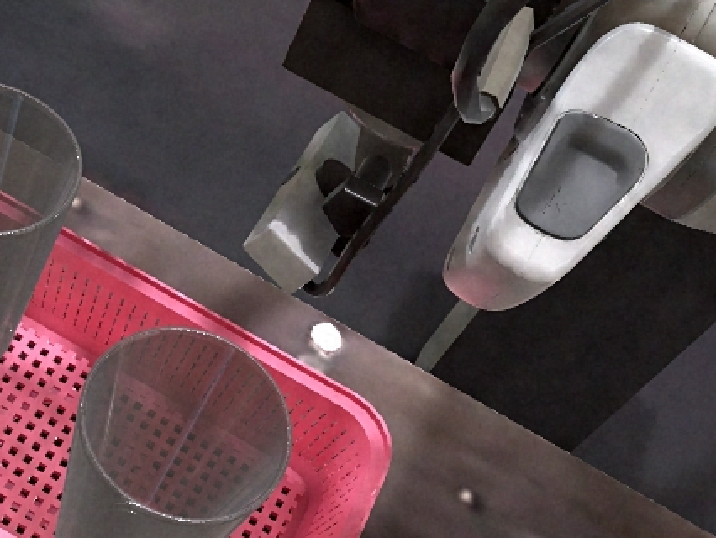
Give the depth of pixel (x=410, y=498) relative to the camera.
0.560 m
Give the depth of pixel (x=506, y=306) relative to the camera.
0.311 m
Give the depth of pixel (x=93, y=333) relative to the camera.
0.534 m
